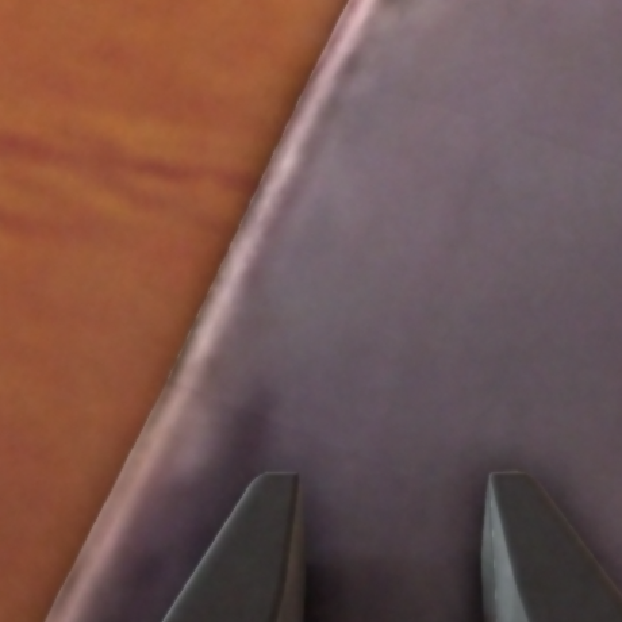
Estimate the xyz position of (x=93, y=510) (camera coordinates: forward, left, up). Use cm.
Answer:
(10.3, 1.8, -1.7)

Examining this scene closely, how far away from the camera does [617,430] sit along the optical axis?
0.095 m

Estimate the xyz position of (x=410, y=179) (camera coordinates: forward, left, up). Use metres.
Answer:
(0.103, -0.008, 0.011)

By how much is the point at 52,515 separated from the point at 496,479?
0.039 m

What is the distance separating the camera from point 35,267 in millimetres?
110

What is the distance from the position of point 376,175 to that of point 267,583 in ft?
0.145

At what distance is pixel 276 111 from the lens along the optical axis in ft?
0.375

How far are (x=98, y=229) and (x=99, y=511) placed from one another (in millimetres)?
26

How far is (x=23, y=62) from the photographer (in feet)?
0.384

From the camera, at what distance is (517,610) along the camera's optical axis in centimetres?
7.0

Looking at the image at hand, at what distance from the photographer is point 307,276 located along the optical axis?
104 mm

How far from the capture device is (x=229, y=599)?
0.227ft

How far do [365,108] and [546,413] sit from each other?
31 millimetres

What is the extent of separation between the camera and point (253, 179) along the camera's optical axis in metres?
0.112

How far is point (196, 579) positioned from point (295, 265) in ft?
0.125

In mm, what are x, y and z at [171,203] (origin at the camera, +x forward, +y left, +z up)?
(112, 13, 10)

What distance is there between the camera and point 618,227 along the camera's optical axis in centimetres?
9.9

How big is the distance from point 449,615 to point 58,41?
6.5cm
